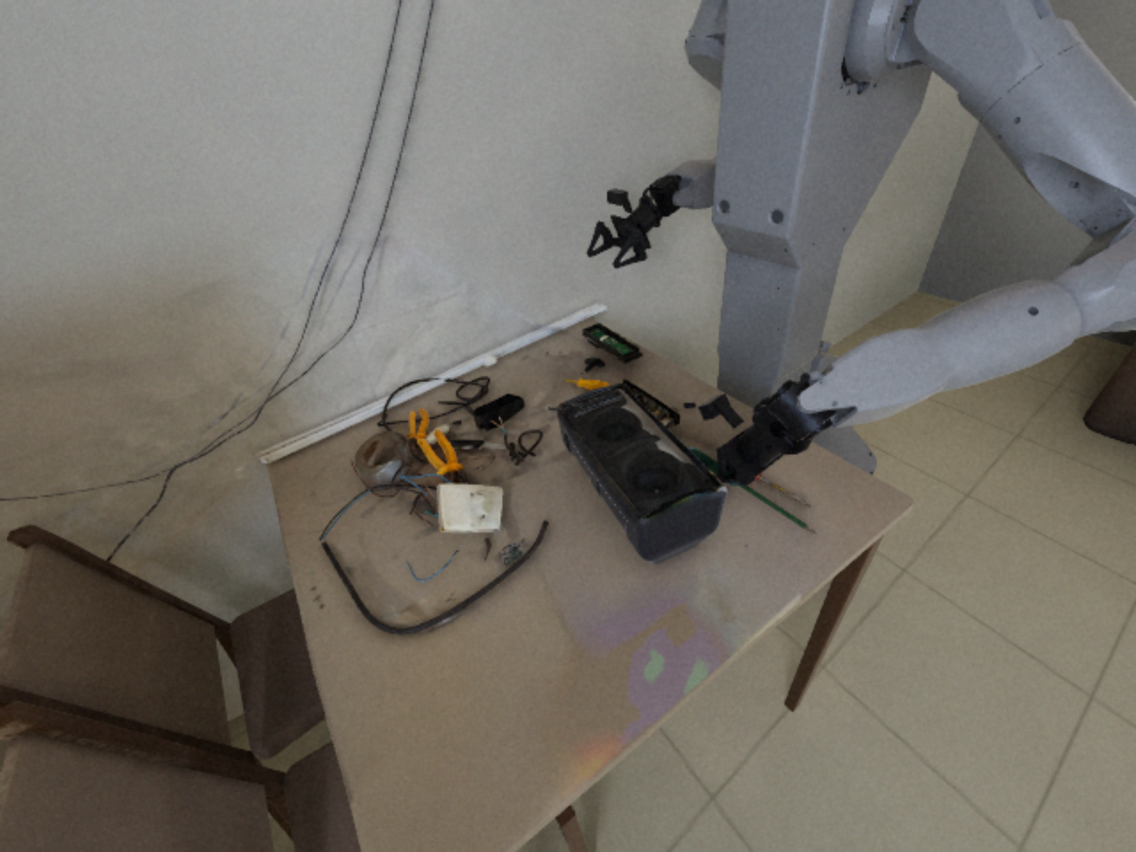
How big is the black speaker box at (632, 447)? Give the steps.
Physical size: about 31.9 cm
Endpoints: (593, 388), (697, 544)
Apparent size = sqrt((697 - 593)^2 + (544 - 388)^2) = 187 px
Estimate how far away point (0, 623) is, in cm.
96.0
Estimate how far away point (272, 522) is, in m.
1.134
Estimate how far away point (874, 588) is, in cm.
149.6
